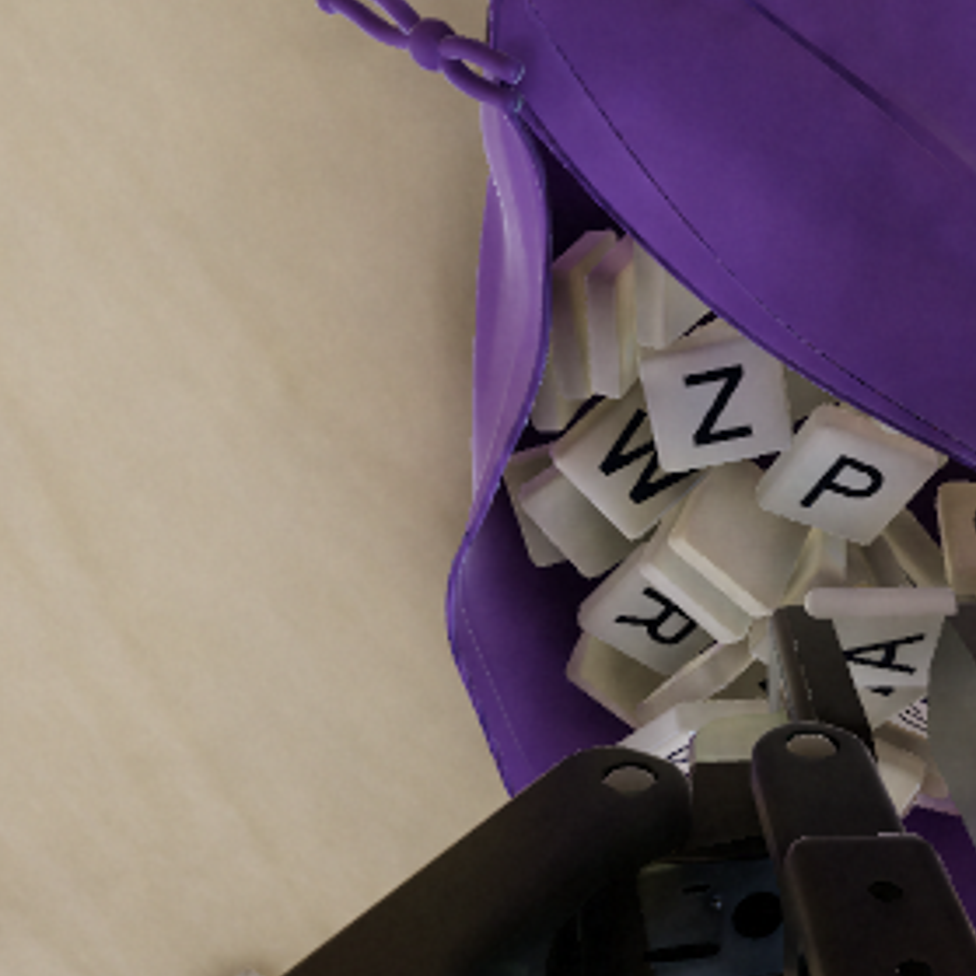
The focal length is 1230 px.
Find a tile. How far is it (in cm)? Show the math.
Position in the image: (732, 411)
Endpoints: (647, 410), (782, 383)
Apparent size = √((782 - 647)² + (410 - 383)²) = 138 px
Real size ≈ 1.9 cm
Distance = focal length · real size / apparent size = 1230 · 1.9 / 138 = 16.9 cm
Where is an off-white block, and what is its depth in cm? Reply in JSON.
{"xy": [872, 624], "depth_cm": 15.9}
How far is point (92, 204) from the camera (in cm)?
18.2
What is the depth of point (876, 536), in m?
0.184
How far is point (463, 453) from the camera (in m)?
0.200
